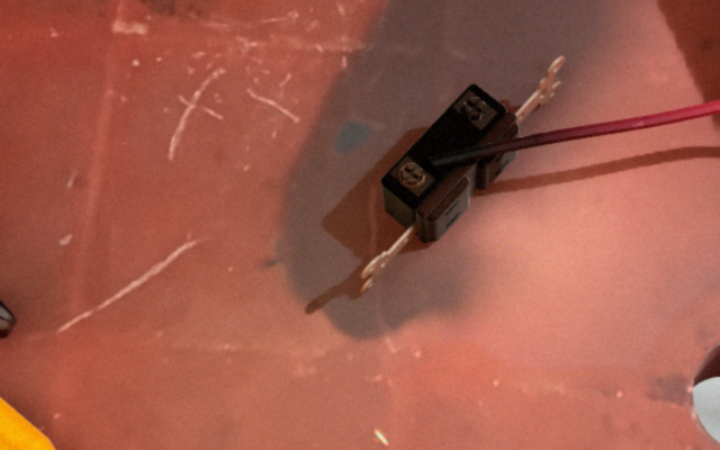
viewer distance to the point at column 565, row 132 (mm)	540
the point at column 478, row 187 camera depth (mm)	569
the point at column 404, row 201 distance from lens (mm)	544
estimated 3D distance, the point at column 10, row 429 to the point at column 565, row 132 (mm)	209
